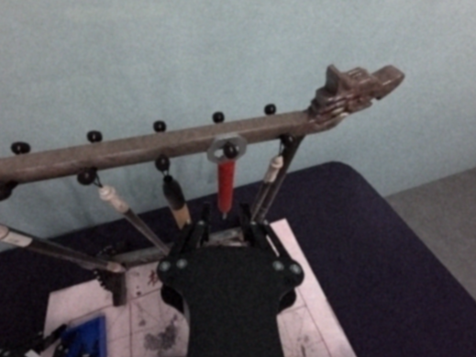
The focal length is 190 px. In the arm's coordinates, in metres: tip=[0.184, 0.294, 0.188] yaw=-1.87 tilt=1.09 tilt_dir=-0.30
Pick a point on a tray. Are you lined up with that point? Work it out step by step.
Tray: at (93, 328)
Going straight down, the gripper lands at: (221, 257)
Error right in the image ~ -0.218 m
Error up in the image ~ -0.112 m
Image right, in the arm's axes = (cos(yaw), sin(yaw)) = (cos(-1.87), sin(-1.87)) = (-0.295, -0.956)
Image up, in the arm's axes = (-sin(yaw), cos(yaw)) = (0.956, -0.295)
Move = error right * image right + error up * image up = -0.218 * (-0.295, -0.956) + (-0.112) * (0.956, -0.295) = (-0.043, 0.241) m
New position = tip + move = (0.184, 0.294) + (-0.043, 0.241) = (0.141, 0.535) m
Length of the move = sqrt((-0.043)**2 + 0.241**2) = 0.245 m
Lined up (within 0.02 m)? 0.245 >= 0.02, so no
